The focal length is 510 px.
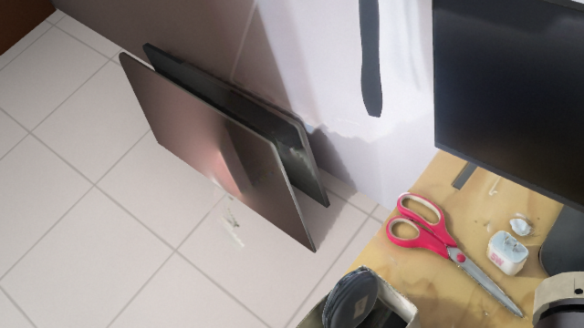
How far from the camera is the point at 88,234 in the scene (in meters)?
1.747

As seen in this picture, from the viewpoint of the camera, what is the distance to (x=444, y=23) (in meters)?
0.480

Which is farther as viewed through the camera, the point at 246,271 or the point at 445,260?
the point at 246,271

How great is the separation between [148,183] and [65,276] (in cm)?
40.6

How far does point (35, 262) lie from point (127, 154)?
0.485 metres

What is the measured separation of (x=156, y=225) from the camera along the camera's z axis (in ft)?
5.619

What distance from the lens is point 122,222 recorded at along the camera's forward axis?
174.5 cm

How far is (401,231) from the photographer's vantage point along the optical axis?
73.6 centimetres

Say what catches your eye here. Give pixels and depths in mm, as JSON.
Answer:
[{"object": "dark round case", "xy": [363, 290], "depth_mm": 605}, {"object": "white plug charger", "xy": [497, 251], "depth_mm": 655}, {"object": "red-handled scissors", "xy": [484, 282], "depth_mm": 668}]

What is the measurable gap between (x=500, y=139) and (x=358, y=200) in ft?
3.416

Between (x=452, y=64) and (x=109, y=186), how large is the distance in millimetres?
1563

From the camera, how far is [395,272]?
2.316 feet

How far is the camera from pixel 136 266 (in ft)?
5.400

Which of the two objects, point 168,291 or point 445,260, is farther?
point 168,291

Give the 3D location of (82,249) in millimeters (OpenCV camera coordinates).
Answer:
(-710, 289, 1721)

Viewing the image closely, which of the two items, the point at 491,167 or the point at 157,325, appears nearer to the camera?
the point at 491,167

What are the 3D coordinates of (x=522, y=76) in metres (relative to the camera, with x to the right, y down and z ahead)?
(0.216, -0.082, 0.476)

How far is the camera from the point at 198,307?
1.531m
